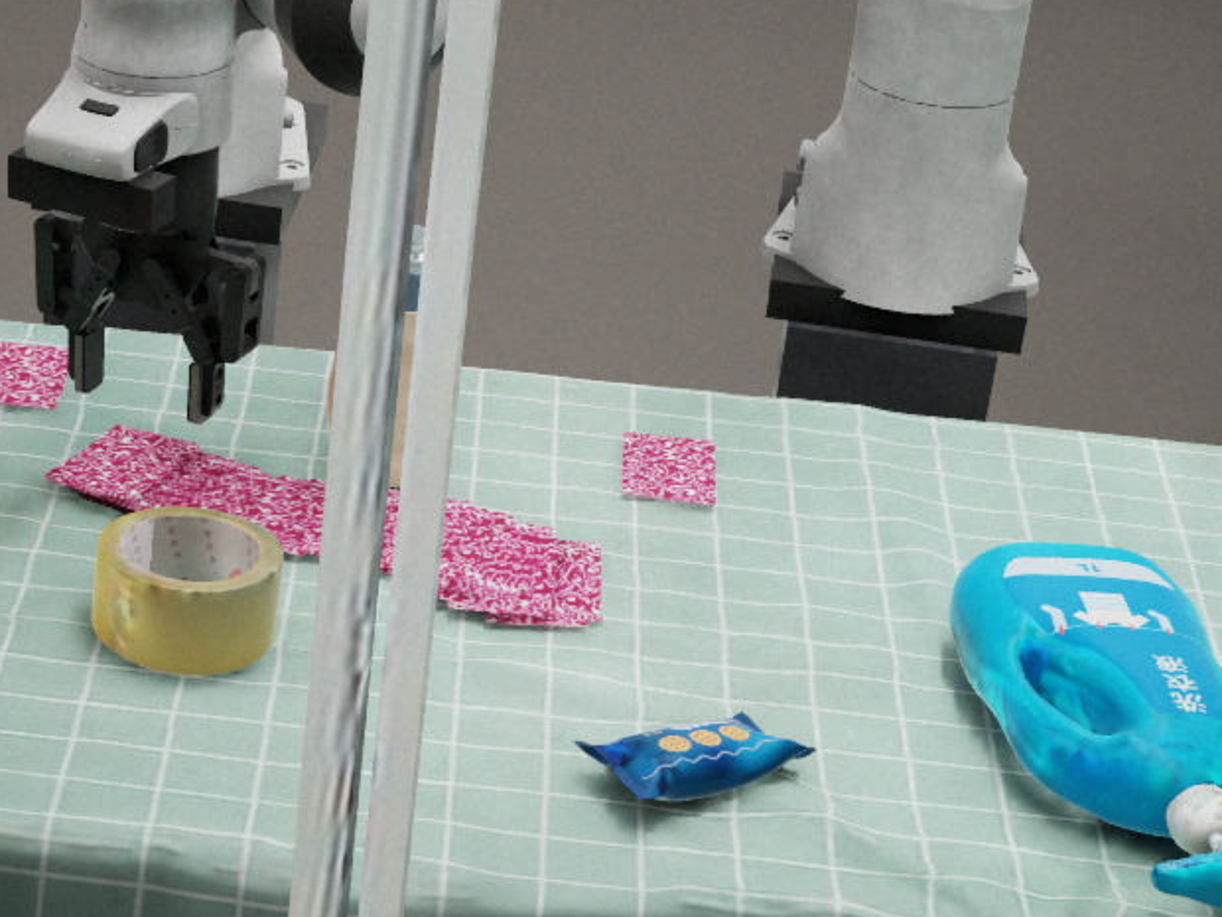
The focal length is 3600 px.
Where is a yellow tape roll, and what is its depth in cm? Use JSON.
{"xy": [202, 588], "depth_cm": 187.2}
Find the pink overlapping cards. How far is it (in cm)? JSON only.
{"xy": [223, 486], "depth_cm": 208.4}
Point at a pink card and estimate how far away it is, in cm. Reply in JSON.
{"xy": [6, 383], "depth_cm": 217.8}
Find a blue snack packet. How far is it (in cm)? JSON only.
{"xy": [682, 756], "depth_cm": 181.3}
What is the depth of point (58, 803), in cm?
176.0
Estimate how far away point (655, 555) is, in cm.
207.4
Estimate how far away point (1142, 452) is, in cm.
226.8
